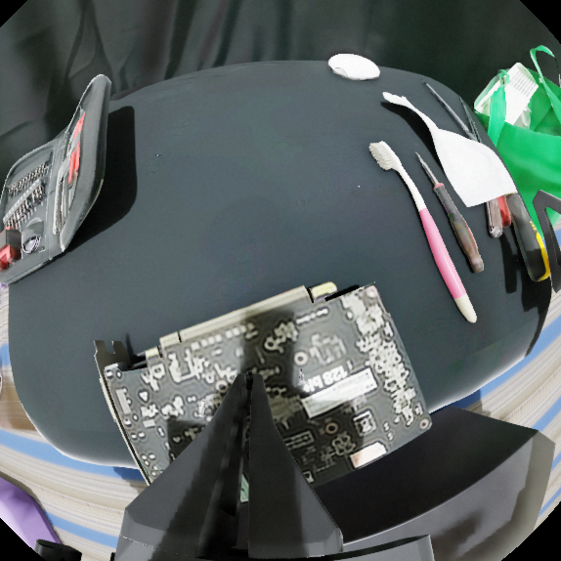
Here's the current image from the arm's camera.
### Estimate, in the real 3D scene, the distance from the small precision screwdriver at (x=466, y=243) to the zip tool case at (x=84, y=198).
29.3 centimeters

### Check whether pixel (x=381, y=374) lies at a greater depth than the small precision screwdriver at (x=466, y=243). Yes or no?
no

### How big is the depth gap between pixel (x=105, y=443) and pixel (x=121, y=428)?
3.4 centimeters

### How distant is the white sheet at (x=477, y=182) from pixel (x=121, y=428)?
35.0 centimeters

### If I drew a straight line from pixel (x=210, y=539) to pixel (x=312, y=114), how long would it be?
28.7 centimeters

